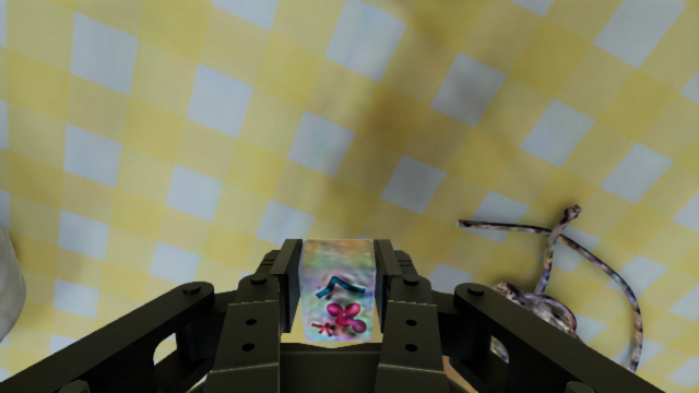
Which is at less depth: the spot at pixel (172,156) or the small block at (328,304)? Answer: That would be the small block at (328,304).
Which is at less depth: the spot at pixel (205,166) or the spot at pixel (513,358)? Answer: That would be the spot at pixel (513,358).
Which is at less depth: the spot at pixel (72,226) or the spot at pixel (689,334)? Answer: That would be the spot at pixel (72,226).
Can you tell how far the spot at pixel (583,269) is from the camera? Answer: Around 22.5 cm.
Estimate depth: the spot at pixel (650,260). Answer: 22.2 cm or so.
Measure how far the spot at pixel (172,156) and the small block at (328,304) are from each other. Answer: That's roughly 11.4 cm.
